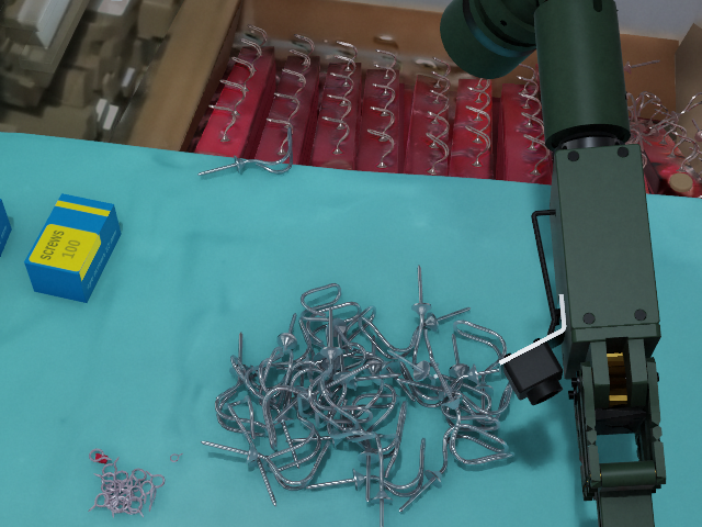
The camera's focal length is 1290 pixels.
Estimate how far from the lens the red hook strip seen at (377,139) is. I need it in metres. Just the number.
1.28
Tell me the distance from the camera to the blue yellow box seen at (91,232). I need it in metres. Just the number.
0.81
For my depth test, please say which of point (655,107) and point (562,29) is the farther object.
point (655,107)
